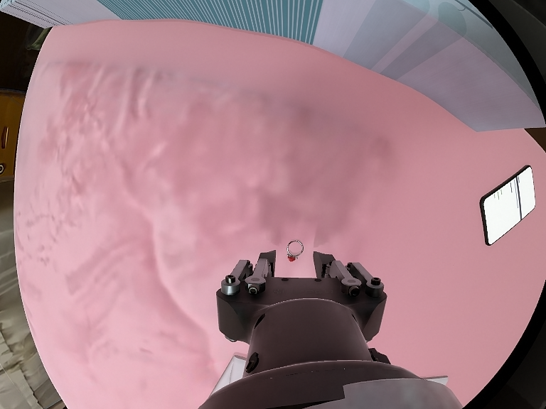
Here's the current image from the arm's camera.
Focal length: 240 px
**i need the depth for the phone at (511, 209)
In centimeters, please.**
~21.4 centimeters

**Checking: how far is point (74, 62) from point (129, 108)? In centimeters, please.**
~14.4 centimeters

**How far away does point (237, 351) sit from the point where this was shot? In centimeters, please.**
~28.2 centimeters

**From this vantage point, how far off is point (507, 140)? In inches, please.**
~8.2 inches

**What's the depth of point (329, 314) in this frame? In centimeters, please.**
~7.8 centimeters

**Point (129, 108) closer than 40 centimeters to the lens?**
yes

